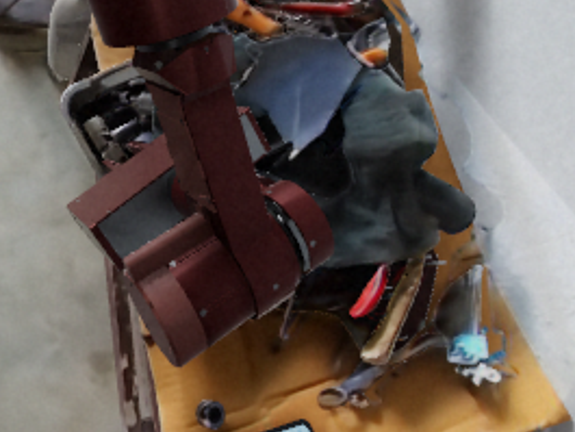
Q1. What's the extra depth of pixel column 456, row 179 beyond the dark crumpled cloth at column 406, row 133? (Unit: centimeters)
A1. approximately 20 centimetres

Q2. Distance from the grey cloth sheet at column 307, row 94 to pixel column 304, row 229? (Unit: centimeters)
A2. approximately 36 centimetres

Q3. What's the length of the vector from pixel column 456, row 179 to the dark crumpled cloth at column 406, row 133? (Unit: centimeters)
A3. approximately 23 centimetres

Q4. How far does pixel column 235, row 131 sit from pixel column 218, row 394? (Unit: centimeters)
A4. approximately 42 centimetres

Q5. the depth at the grey cloth sheet at column 307, row 94? (Unit: centimeters)
A5. approximately 60 centimetres

Q6. Estimate the distance between the camera and pixel column 304, row 229. (Unit: centimeters)
A6. approximately 28 centimetres

Q7. How far is pixel column 207, row 176 away from pixel column 220, row 159? (Unit: centimeters)
A7. approximately 1 centimetre

Q8. What depth would a depth sensor at the camera report for pixel column 218, row 394? (Unit: centimeters)
A8. approximately 58 centimetres

